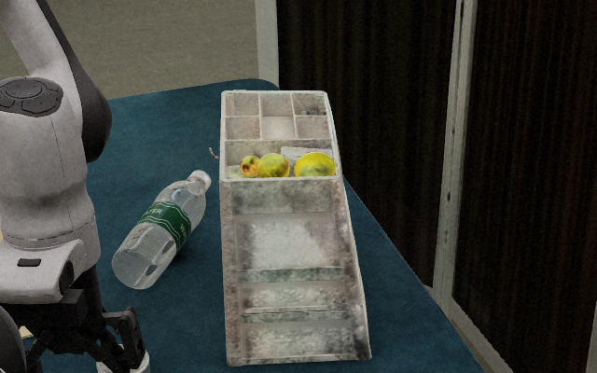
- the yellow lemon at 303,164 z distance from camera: 1.11 m
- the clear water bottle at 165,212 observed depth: 1.39 m
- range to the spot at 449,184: 2.24 m
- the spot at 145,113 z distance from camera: 1.76 m
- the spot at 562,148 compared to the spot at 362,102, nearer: the spot at 562,148
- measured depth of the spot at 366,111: 2.32 m
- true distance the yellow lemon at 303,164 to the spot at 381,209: 1.33 m
